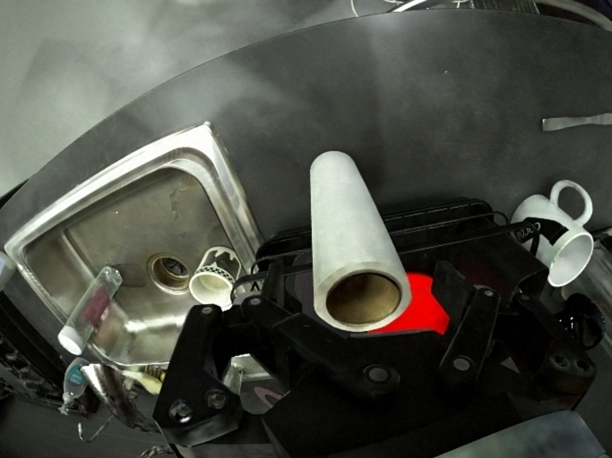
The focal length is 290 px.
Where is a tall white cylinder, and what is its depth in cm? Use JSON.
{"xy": [349, 233], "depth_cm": 15.5}
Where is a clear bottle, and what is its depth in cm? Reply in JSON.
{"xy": [96, 299], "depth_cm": 47.8}
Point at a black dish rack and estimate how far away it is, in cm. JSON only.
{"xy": [499, 230], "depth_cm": 21.3}
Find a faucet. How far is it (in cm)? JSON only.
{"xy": [125, 409], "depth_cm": 29.4}
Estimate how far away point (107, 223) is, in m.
0.489
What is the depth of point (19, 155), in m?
1.021
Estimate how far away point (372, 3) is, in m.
0.760
